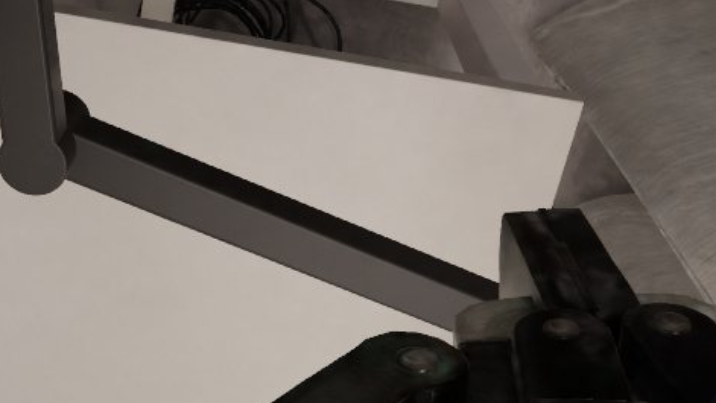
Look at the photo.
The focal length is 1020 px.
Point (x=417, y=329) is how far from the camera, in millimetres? 983 mm
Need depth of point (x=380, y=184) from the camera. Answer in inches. 36.0 in
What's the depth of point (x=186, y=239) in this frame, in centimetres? 92.9 cm
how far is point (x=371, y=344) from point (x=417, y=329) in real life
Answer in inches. 34.1 in
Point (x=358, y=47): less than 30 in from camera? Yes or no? no
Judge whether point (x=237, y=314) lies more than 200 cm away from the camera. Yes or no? no
